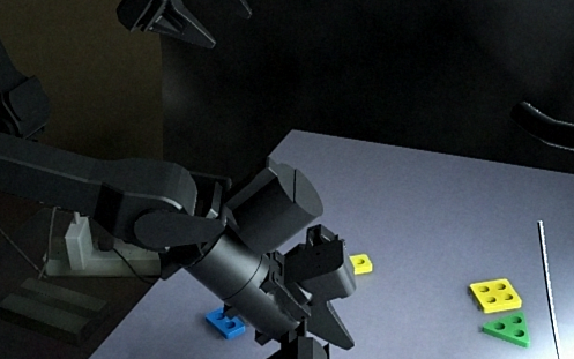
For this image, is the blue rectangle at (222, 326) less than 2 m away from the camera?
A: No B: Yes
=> B
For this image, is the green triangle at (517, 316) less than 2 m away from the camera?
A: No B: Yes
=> B
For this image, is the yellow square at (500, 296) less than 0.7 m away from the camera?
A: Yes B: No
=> B
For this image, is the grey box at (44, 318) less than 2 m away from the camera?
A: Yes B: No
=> A
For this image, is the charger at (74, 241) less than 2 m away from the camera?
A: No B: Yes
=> B
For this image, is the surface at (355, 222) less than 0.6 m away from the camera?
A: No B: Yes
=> A
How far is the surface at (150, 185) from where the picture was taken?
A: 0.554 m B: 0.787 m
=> B
